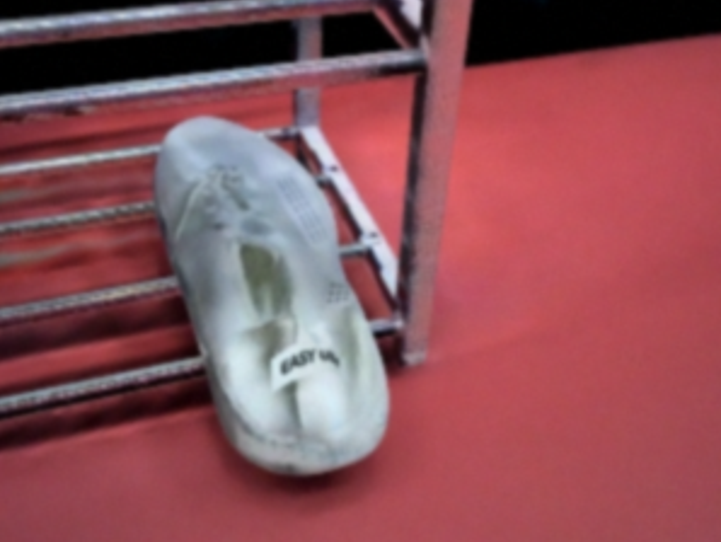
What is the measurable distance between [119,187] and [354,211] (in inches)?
7.38

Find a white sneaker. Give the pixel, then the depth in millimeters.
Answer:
[243, 221], 459 millimeters

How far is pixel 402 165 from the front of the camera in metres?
0.65

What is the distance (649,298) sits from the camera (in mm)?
550

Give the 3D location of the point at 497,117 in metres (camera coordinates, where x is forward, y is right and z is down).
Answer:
(0.713, 0.114, -0.128)

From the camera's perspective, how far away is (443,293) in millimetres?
545

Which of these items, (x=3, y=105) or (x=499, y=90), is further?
(x=499, y=90)

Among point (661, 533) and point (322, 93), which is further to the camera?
point (322, 93)

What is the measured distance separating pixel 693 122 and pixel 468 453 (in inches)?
16.36

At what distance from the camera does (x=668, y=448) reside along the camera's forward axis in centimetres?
45.9

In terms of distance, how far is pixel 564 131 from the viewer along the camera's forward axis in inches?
27.58

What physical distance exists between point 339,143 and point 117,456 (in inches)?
12.63

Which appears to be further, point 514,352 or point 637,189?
point 637,189

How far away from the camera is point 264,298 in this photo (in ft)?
1.42

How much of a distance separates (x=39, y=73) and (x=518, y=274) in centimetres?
39.0

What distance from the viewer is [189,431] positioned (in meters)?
0.46

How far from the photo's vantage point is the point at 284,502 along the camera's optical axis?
425mm

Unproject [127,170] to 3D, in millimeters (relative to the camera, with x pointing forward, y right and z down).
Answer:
(632, -172, -74)
